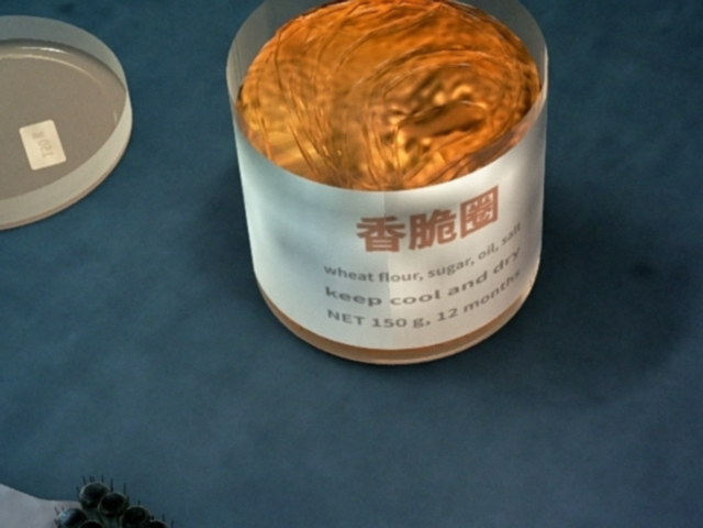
Input: Depth order question: does the clear snack tub at (x=405, y=204) come after the point at (x=583, y=270) going away from the camera? Return JSON.
Output: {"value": false}
Input: From the camera, how far is the point at (x=381, y=399)? I need it in meters. Return JSON.
Output: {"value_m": 0.446}
Input: depth of the point at (x=302, y=373)
I need it in meters. Return JSON.
Output: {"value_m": 0.454}
Input: From where this photo was taken, how far away is the point at (x=167, y=359)? I need it in meters. Return JSON.
Output: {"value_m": 0.460}
Input: Could you work out the distance between the point at (x=583, y=270) and the clear snack tub at (x=405, y=204)? I need it in meters. Return JSON.
Output: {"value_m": 0.088}
Input: What's the depth of the point at (x=411, y=76) in this frame? I need it in meters. Return JSON.
Output: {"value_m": 0.432}
Input: What's the spatial distance between the point at (x=338, y=193) and the point at (x=167, y=359)? I need it in meters. Return JSON.
Output: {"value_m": 0.084}
Input: Is the separation between the point at (x=338, y=193) and the camera under 0.2 meters? Return JSON.
Output: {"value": false}
